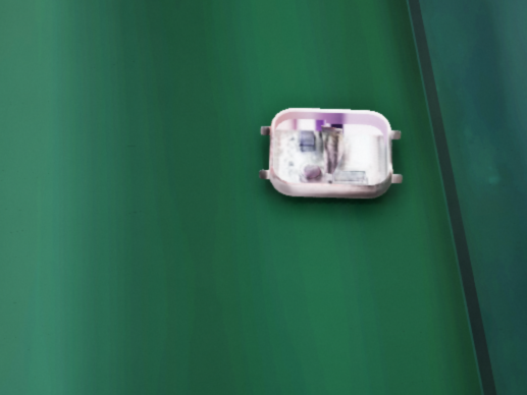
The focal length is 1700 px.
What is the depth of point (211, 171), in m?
0.64
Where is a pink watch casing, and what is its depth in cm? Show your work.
Pixel: (332, 149)
Edges: (269, 151), (392, 155)
Span in pixels = sqrt((392 - 269)**2 + (155 - 151)**2) = 123 px
Physical span ~ 4.6 cm
Depth = focal length * physical span / span in pixels = 1700 * 4.6 / 123 = 63.6 cm
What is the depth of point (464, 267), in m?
0.61
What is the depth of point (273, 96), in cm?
66.4
